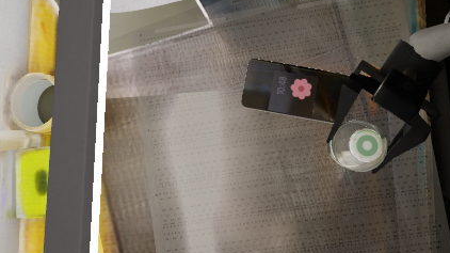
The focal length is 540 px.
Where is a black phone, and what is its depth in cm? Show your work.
Position in the image: (290, 85)
Edge pixels: (290, 116), (299, 66)
Span in the image = sqrt((299 - 290)^2 + (116 - 66)^2) = 51 px
Actual span ≈ 7.6 cm
Depth = focal length * actual span / span in the image = 540 * 7.6 / 51 = 80.5 cm
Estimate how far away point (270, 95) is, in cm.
81.0
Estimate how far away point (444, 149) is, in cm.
126.9
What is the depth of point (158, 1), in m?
0.866
